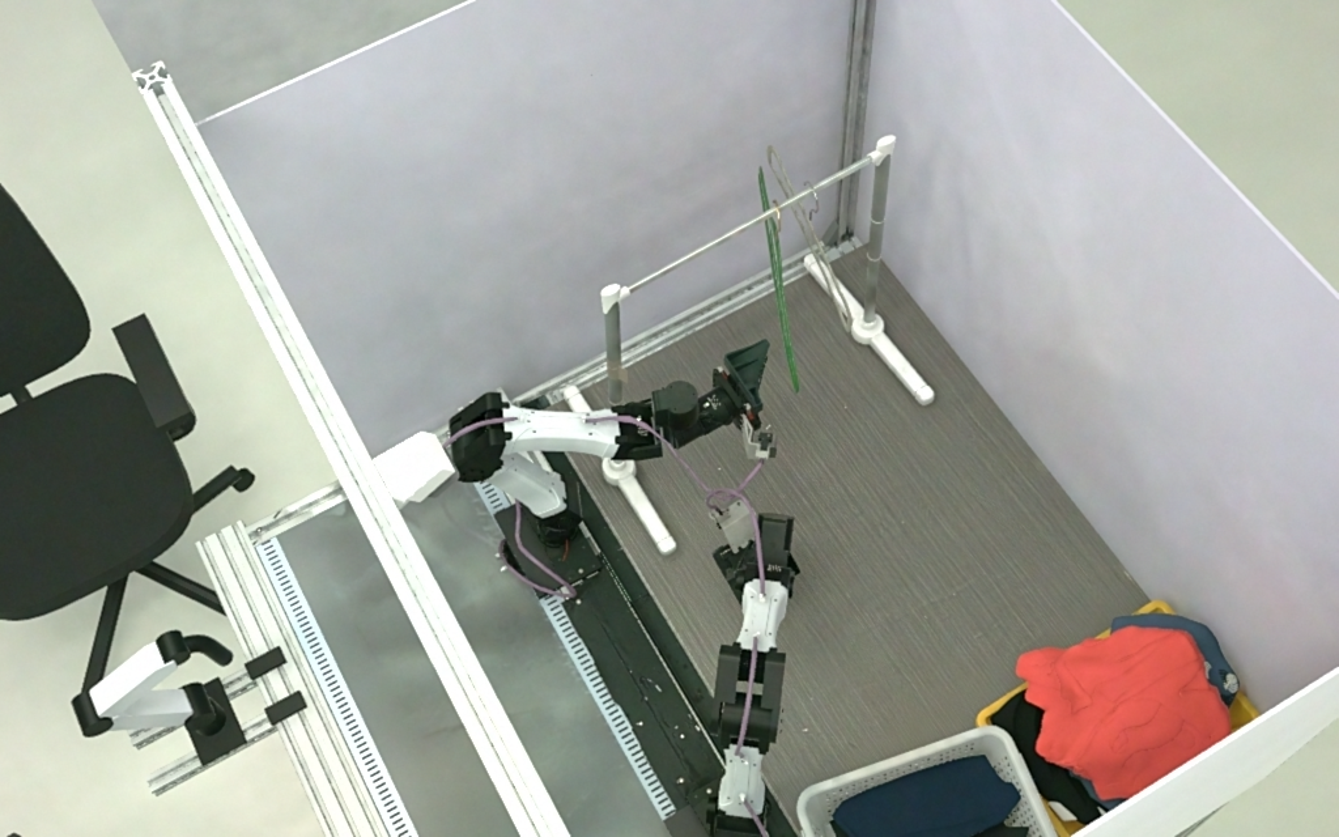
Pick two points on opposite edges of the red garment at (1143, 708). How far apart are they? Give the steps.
Physical size ≈ 27.2 cm
Endpoints: (1039, 735), (1217, 690)
Apparent size = √((1217 − 1039)² + (735 − 690)²) = 184 px
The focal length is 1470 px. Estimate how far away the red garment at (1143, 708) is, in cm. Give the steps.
Distance = focal length × physical size / apparent size = 1470 × 27.2 / 184 = 217.3 cm
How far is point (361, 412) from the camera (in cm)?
253.8
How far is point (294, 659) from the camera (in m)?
2.49
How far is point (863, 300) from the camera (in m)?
2.75
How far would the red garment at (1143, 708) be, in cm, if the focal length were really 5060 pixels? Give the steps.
Distance = focal length × physical size / apparent size = 5060 × 27.2 / 184 = 748.0 cm
